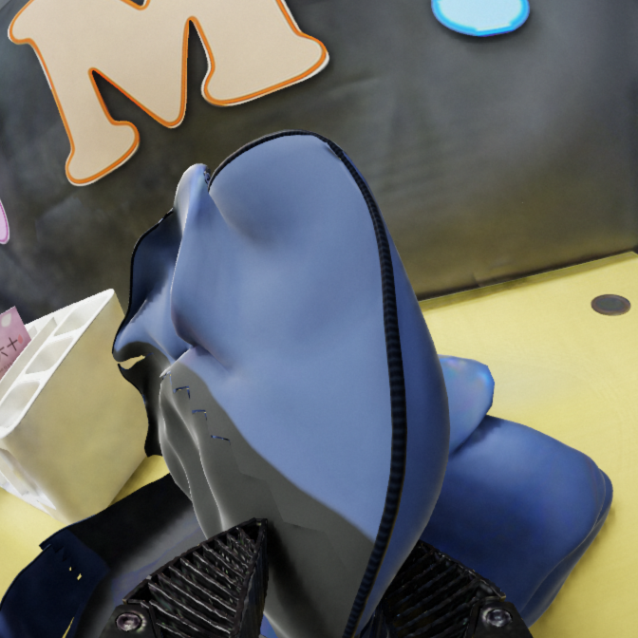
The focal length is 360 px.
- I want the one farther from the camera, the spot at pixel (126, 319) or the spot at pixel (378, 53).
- The spot at pixel (378, 53).
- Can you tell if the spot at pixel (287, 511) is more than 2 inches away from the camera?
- Yes.
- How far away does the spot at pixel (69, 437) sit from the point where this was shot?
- Approx. 11.3 inches.
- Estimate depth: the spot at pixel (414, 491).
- Approx. 1.8 inches.
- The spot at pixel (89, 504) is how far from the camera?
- Approx. 11.3 inches.
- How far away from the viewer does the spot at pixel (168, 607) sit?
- Approx. 2.1 inches.
